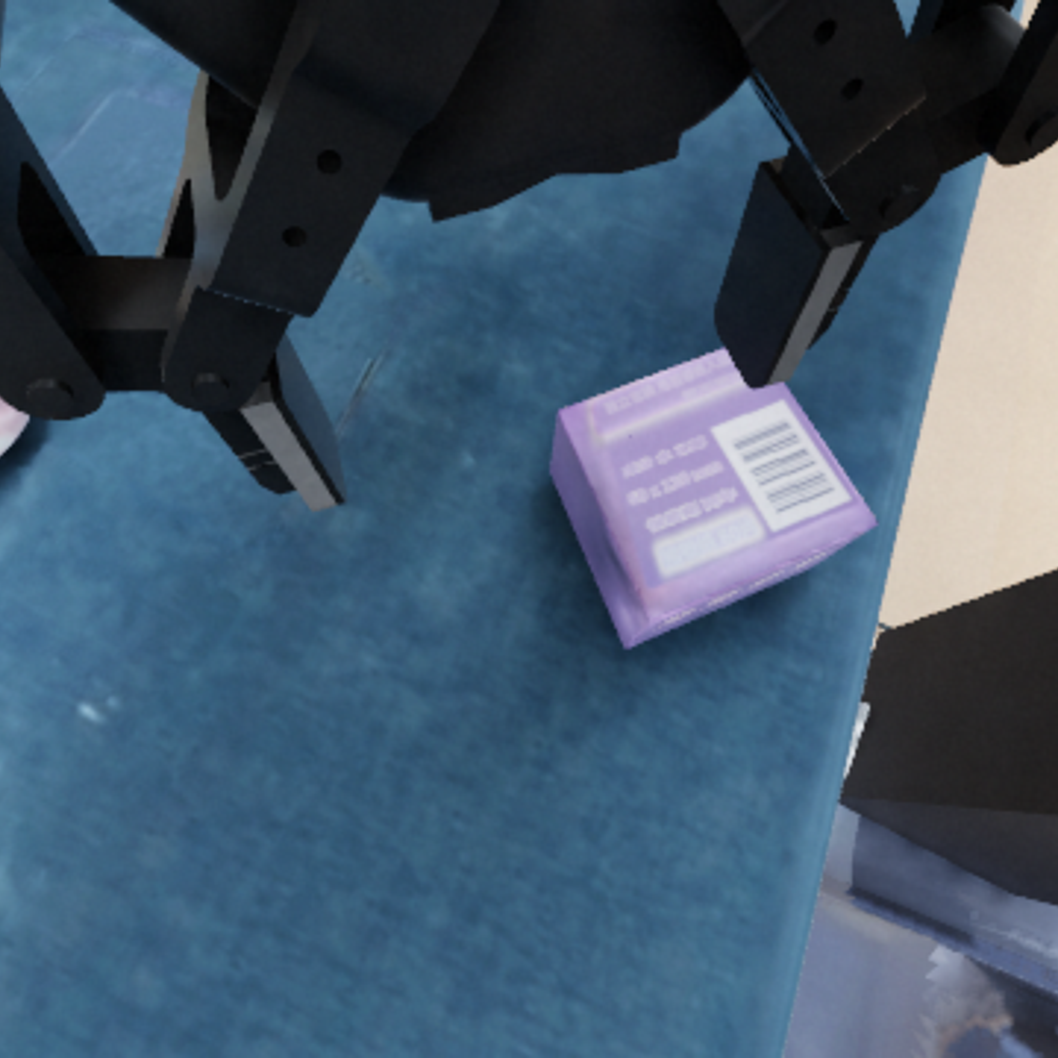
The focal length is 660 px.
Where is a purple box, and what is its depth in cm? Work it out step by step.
Pixel: (674, 539)
Edges: (576, 536), (816, 431)
Size in pixels = sqrt((816 - 576)^2 + (536 - 431)^2) = 262 px
Physical size ≈ 7.7 cm
Distance = focal length * physical size / size in pixels = 660 * 7.7 / 262 = 19.4 cm
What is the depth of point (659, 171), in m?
0.28
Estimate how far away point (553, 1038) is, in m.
0.18
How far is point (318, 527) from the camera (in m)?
0.23
